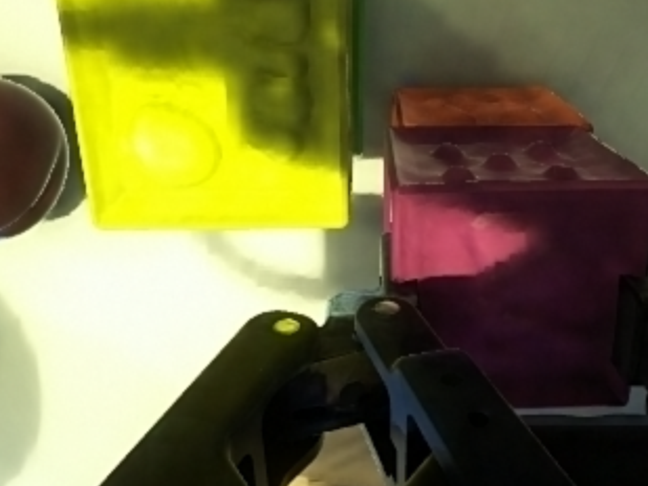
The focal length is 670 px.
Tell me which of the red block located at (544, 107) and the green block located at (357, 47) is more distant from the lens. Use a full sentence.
Between the red block located at (544, 107) and the green block located at (357, 47), the one lying at greater depth is the red block.
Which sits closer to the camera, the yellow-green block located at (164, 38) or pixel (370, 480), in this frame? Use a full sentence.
For the yellow-green block located at (164, 38) versus pixel (370, 480), closer to the camera is the yellow-green block located at (164, 38).
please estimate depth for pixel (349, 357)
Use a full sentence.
Looking through the camera, pixel (349, 357) is about 4.8in away.
